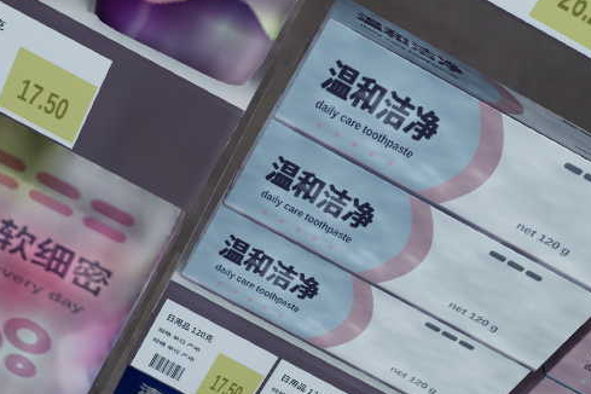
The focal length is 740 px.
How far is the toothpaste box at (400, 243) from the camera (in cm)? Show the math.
Physical size ≈ 17.0 cm
Opposite edges: (252, 146), (558, 347)
Size in pixels = √((558 - 252)² + (347 - 146)²) = 366 px
Depth = focal length · physical size / size in pixels = 740 · 17.0 / 366 = 34.4 cm
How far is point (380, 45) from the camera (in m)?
0.30
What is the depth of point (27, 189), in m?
0.37
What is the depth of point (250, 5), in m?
0.30
